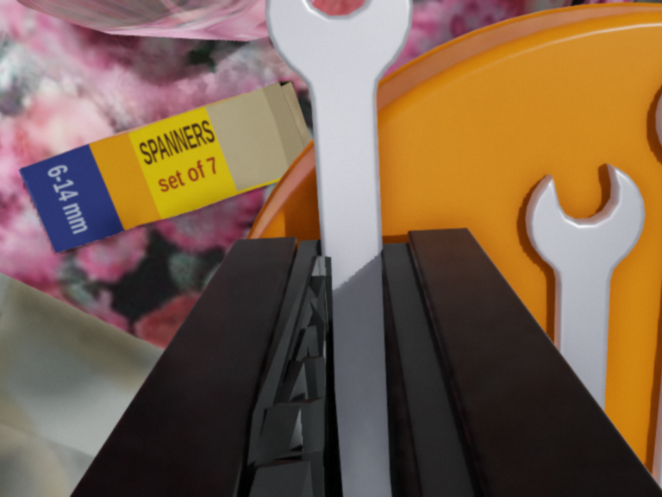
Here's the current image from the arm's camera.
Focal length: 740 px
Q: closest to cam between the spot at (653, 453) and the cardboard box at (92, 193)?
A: the spot at (653, 453)
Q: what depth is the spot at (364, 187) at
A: 2.9 in
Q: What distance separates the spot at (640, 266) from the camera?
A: 3.4 in
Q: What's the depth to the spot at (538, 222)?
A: 3.2 in
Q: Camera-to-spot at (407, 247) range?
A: 2.9 in
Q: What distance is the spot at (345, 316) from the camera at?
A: 3.0 in
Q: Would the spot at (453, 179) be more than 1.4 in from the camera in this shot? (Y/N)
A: Y
